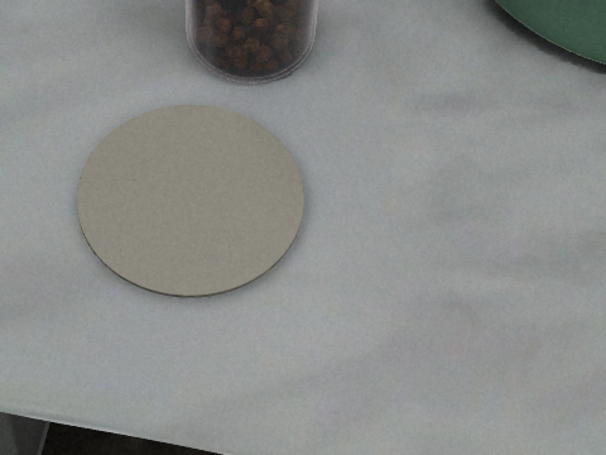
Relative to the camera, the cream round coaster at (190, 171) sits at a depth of 32.7 inches.
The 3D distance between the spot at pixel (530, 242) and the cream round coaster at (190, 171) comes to 7.6 inches.
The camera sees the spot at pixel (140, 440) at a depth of 59.9 inches.
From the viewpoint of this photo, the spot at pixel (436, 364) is 30.7 inches away.
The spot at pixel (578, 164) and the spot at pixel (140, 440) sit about 31.0 inches from each other.
